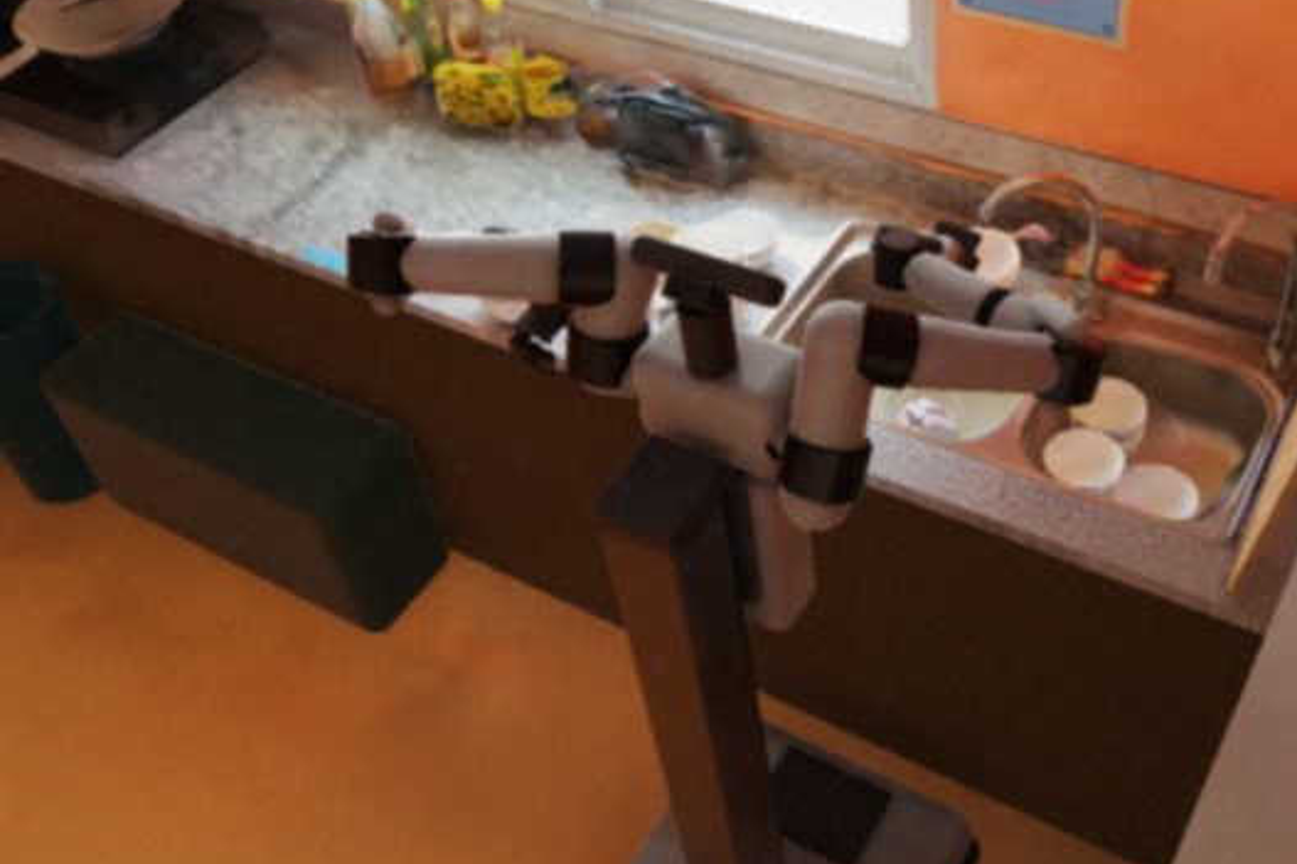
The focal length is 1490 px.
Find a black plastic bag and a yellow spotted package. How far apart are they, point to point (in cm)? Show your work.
Black plastic bag: pixel (643, 107), depth ≈ 260.2 cm
Yellow spotted package: pixel (488, 97), depth ≈ 279.1 cm
Difference in the image plane ≈ 31.3 cm
Depth difference = 279.1 - 260.2 = 18.9 cm
Distance = sqrt(difference in the image plane^2 + depth difference^2) = sqrt(31.3^2 + 18.9^2) = 36.6 cm
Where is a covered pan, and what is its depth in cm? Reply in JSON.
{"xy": [136, 3], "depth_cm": 306.0}
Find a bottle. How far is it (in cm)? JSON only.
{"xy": [380, 33], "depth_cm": 278.9}
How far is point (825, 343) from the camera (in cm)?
154.8
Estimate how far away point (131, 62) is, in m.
2.935
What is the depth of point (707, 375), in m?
1.623
